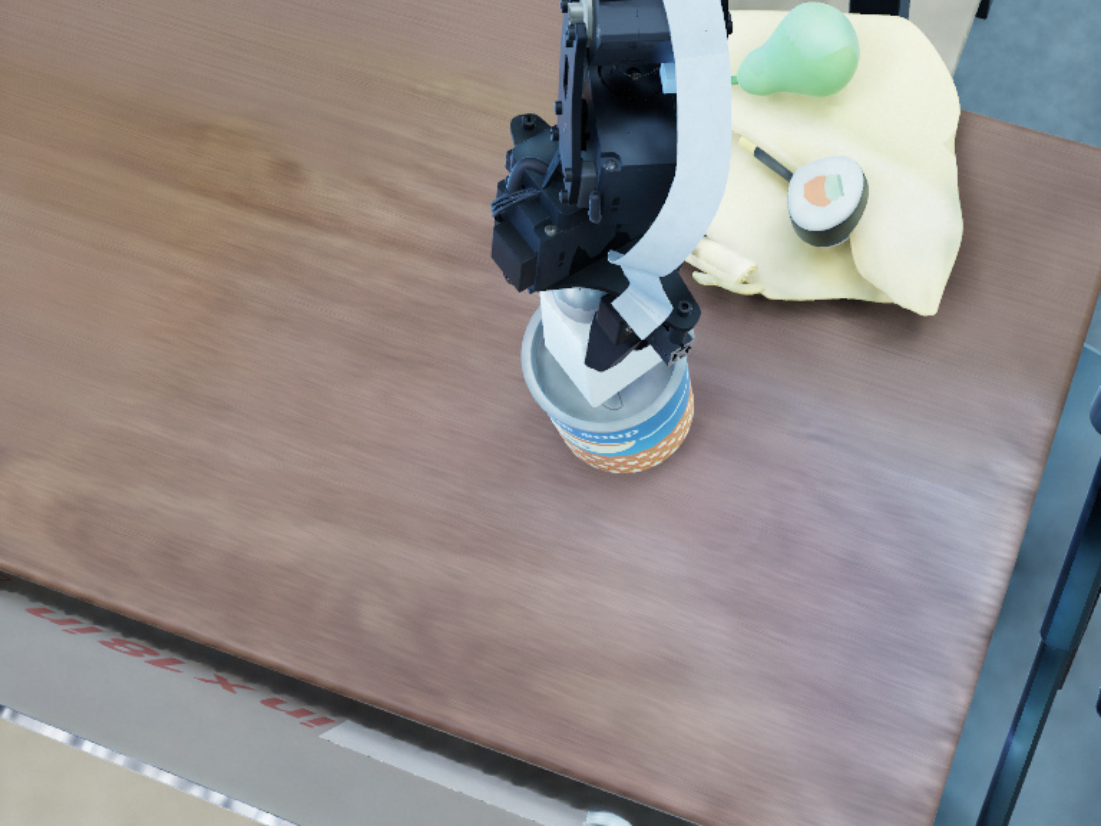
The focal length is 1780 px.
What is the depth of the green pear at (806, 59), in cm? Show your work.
Real size ≈ 4.6 cm
Edge pixels: (773, 94), (847, 18)
Size in the image = √((847 − 773)² + (94 − 18)²) = 106 px
Depth = focal length × real size / size in the image = 1780 × 4.6 / 106 = 77.2 cm
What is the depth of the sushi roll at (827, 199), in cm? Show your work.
Real size ≈ 4.0 cm
Edge pixels: (827, 156), (827, 248)
Size in the image = 248 − 156 = 92 px
Depth = focal length × real size / size in the image = 1780 × 4.0 / 92 = 77.4 cm
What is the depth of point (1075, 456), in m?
1.213
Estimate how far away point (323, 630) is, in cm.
77.1
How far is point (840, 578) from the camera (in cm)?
74.7
